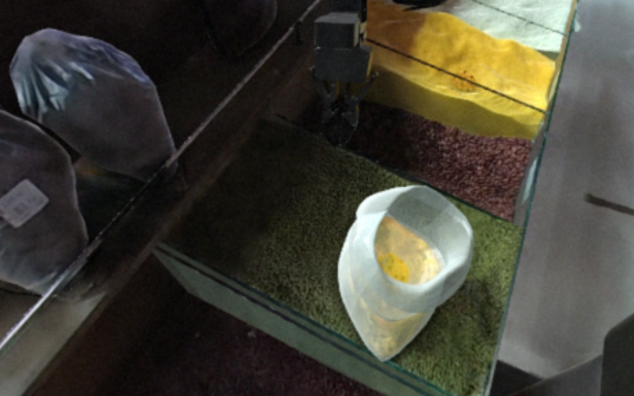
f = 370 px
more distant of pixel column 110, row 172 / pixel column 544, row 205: pixel column 544, row 205
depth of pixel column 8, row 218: 13.7 inches
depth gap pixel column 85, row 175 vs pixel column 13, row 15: 4.0 inches
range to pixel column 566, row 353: 47.1 inches
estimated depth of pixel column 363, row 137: 35.3 inches
